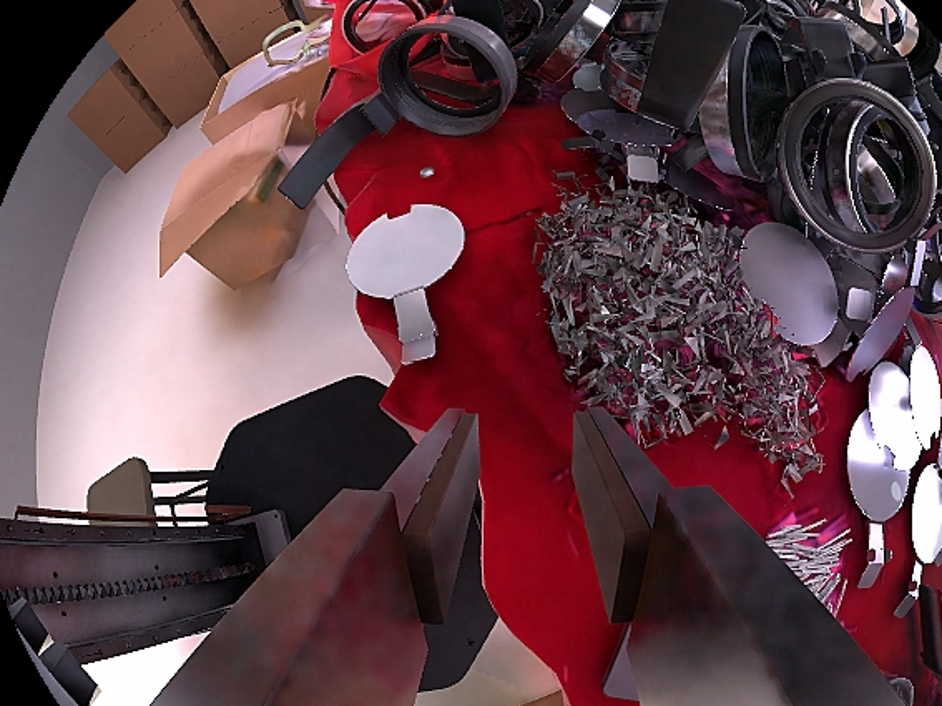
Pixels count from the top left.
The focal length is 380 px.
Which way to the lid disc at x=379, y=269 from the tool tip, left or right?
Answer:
Left.
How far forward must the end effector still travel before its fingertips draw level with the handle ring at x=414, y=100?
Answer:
12.8 cm.
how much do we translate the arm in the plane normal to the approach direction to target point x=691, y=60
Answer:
5.5 cm right and 11.8 cm up.
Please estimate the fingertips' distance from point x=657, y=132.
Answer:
17.8 cm.
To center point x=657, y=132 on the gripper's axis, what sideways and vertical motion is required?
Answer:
6.8 cm right and 12.5 cm up.
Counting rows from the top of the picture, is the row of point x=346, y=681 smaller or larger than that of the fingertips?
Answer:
Larger.
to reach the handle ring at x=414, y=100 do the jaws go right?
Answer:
No.
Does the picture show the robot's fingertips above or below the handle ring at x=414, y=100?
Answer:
Below.
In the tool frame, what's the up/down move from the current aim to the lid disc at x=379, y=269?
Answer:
4.7 cm up.
